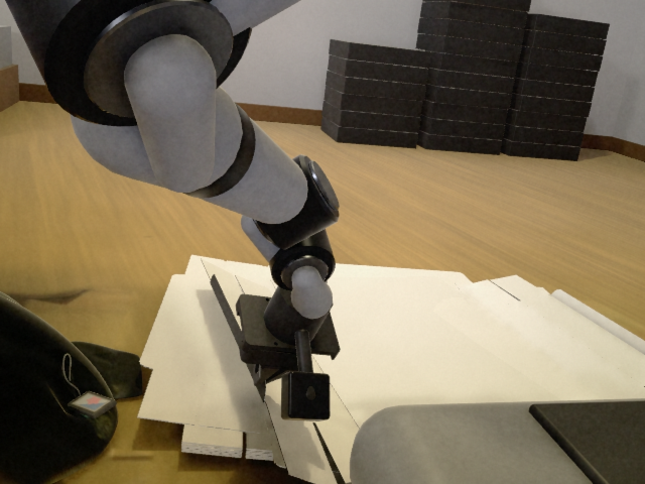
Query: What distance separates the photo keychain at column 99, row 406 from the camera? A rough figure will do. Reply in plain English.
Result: From where the picture was taken, the photo keychain at column 99, row 406 is about 0.71 m away.
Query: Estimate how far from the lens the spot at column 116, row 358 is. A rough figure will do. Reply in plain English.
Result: Looking through the camera, the spot at column 116, row 358 is about 0.85 m away.
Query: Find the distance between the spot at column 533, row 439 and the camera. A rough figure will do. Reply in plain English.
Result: From the lens, the spot at column 533, row 439 is about 0.47 m away.
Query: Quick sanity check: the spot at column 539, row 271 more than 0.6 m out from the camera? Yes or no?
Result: Yes
